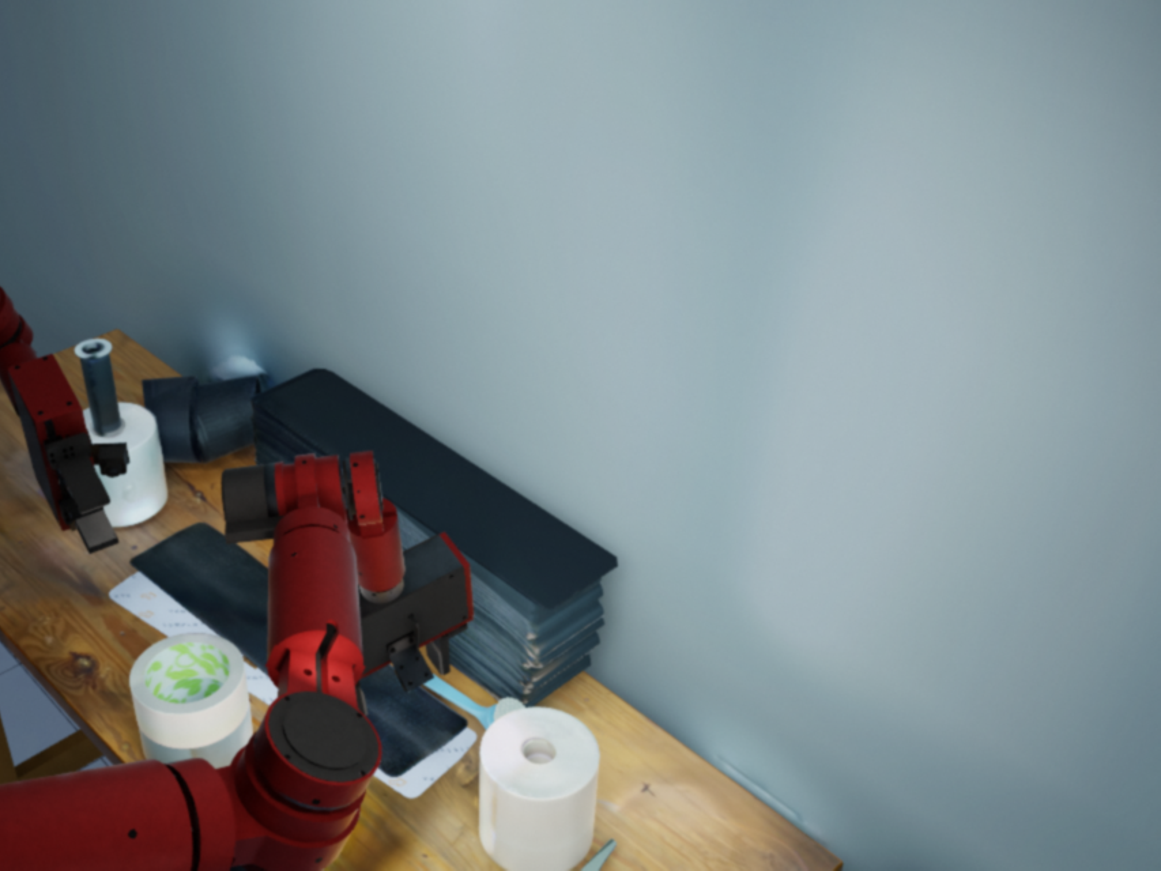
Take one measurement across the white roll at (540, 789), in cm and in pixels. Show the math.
Physical size ≈ 10.1 cm
Endpoints: (479, 789), (597, 789)
Size in pixels = 597 - 479 = 118 px
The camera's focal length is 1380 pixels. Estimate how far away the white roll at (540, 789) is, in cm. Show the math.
Distance = focal length * physical size / size in pixels = 1380 * 10.1 / 118 = 118.1 cm
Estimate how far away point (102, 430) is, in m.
1.555
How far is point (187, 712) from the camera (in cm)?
123.5
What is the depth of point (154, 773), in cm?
80.8
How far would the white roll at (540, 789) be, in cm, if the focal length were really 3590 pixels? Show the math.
Distance = focal length * physical size / size in pixels = 3590 * 10.1 / 118 = 307.3 cm
